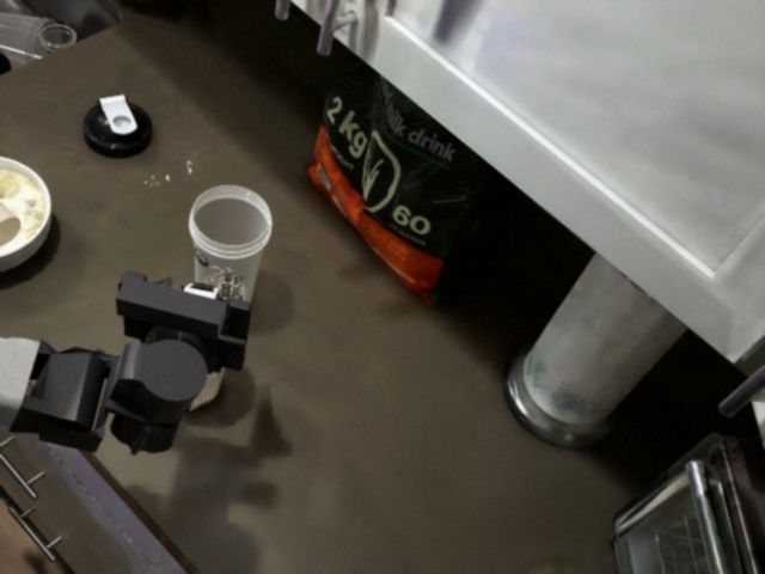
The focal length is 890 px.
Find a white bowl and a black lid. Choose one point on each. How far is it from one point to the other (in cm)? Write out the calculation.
White bowl: at (36, 243), depth ≈ 108.5 cm
Black lid: at (103, 129), depth ≈ 124.0 cm
Gap across the image ≈ 16.9 cm
Depth gap = 124.0 − 108.5 = 15.5 cm
Total distance = √(gap across the image² + depth gap²) = √(16.9² + 15.5²) = 22.9 cm
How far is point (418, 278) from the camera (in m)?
1.197
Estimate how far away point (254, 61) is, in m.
1.423
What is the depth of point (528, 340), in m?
1.225
